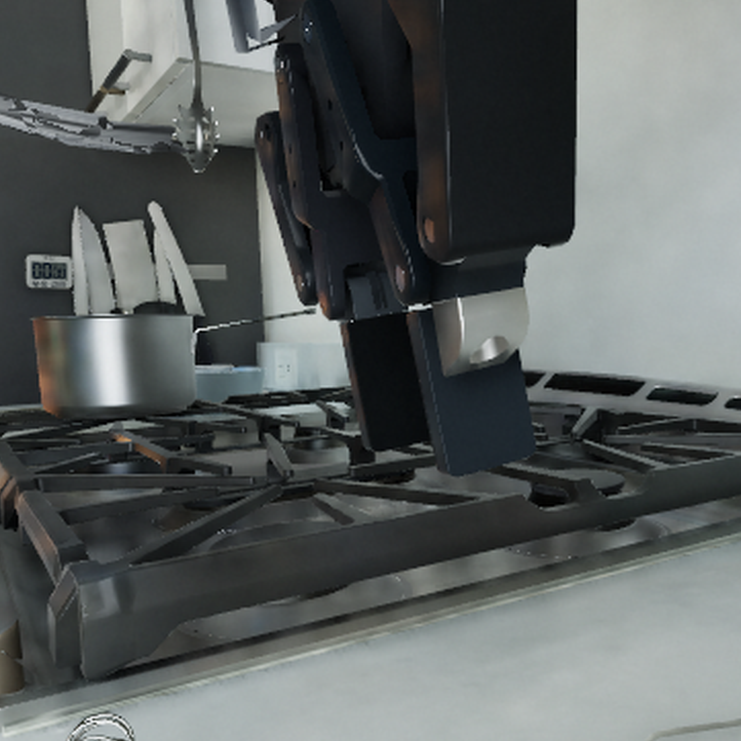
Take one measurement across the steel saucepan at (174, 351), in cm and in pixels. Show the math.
Physical span: about 10.5 cm
Edges: (173, 314), (176, 412)
Apparent span = sqrt((176 - 173)^2 + (412 - 314)^2) = 98 px
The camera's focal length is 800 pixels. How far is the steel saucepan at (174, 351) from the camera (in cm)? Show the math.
Distance = focal length * physical span / apparent span = 800 * 10.5 / 98 = 85.7 cm
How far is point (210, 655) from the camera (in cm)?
30.7
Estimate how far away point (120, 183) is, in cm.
162.7
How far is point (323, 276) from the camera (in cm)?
20.8
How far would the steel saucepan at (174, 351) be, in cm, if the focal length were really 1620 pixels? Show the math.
Distance = focal length * physical span / apparent span = 1620 * 10.5 / 98 = 173.6 cm
